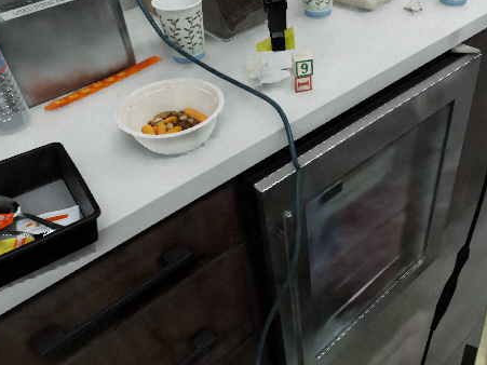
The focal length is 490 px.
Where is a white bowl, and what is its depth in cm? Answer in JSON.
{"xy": [174, 97], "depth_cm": 76.8}
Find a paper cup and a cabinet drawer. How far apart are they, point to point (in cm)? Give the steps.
Paper cup: at (185, 26), depth: about 85.5 cm
Cabinet drawer: at (150, 347), depth: about 77.7 cm
Offset across the image: about 53.4 cm
Depth offset = 85.5 - 77.7 = 7.8 cm
Straight-line distance = sqrt(offset across the image^2 + depth offset^2) = sqrt(53.4^2 + 7.8^2) = 54.0 cm
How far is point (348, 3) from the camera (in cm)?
110.2
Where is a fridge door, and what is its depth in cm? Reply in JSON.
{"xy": [346, 235], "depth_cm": 99.5}
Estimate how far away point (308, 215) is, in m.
0.856
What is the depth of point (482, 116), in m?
1.341
